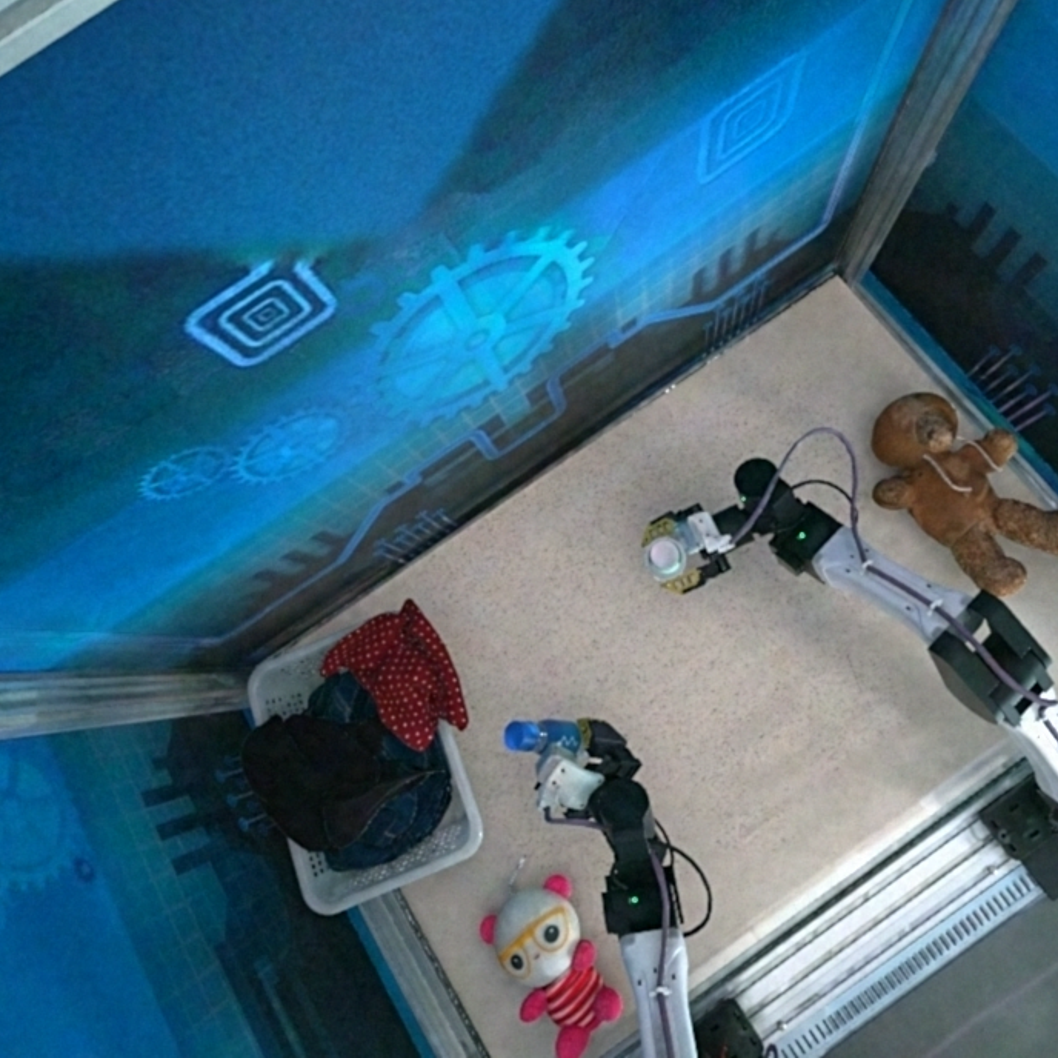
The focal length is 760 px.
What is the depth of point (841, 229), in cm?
120.3
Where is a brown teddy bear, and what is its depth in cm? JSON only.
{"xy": [926, 431], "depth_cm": 108.7}
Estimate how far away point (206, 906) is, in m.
0.89
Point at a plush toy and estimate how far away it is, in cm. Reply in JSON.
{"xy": [563, 977], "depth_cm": 101.7}
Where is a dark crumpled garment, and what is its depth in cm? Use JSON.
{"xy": [312, 789], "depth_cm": 101.7}
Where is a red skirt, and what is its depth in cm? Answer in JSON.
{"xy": [408, 654], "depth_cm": 105.8}
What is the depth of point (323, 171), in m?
0.49
